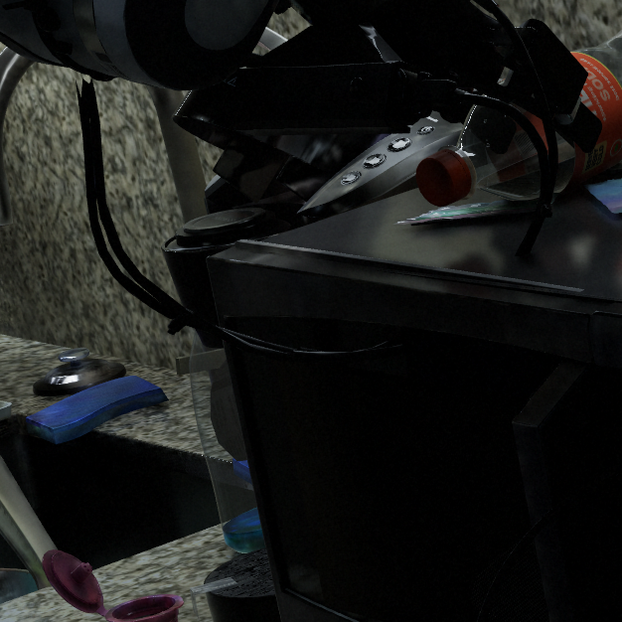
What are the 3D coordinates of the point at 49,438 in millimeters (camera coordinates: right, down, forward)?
(-212, 103, 3089)

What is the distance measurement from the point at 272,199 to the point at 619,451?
24.80 inches

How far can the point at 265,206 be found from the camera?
8.168 feet

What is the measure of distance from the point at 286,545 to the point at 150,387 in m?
0.918

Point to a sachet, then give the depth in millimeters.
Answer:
(454, 211), 2185 millimeters

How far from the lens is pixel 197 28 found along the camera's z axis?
6.464ft

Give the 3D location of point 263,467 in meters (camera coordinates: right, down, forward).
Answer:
(-0.028, 0.091, 2.228)

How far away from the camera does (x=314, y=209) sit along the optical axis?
2379 mm

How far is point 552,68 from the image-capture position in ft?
6.881

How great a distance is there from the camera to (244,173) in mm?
2486

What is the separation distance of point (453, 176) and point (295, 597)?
28.1 cm

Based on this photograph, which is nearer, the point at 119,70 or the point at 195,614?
the point at 119,70

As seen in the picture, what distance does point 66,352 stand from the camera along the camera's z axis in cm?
327.4

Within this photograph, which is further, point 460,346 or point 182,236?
point 182,236

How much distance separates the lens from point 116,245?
6.617 ft

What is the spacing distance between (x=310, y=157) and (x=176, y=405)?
75.2 centimetres

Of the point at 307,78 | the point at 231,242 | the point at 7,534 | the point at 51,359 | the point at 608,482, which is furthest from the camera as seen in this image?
the point at 51,359

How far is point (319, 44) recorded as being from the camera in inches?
81.57
